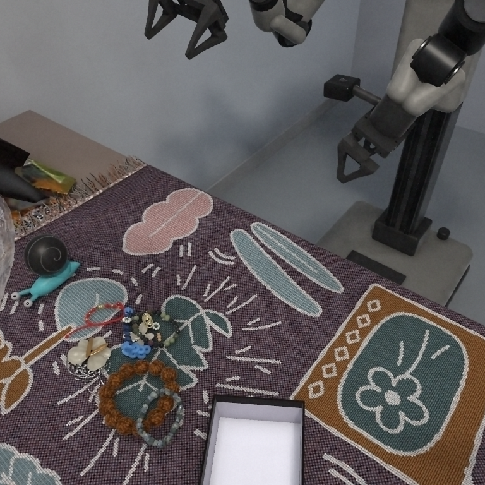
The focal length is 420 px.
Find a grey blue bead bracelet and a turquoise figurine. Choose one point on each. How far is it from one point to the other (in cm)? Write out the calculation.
Grey blue bead bracelet: pixel (178, 415), depth: about 51.3 cm
Turquoise figurine: pixel (50, 261), depth: about 61.7 cm
Gap across the image: about 27.5 cm
Depth gap = 61.7 - 51.3 = 10.4 cm
Distance = sqrt(gap across the image^2 + depth gap^2) = sqrt(27.5^2 + 10.4^2) = 29.4 cm
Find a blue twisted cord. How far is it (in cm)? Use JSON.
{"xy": [134, 347], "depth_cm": 56.7}
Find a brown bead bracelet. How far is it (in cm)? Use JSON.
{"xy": [142, 369], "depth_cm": 54.7}
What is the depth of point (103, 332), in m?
0.609
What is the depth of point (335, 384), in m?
0.540
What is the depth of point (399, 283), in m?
1.352
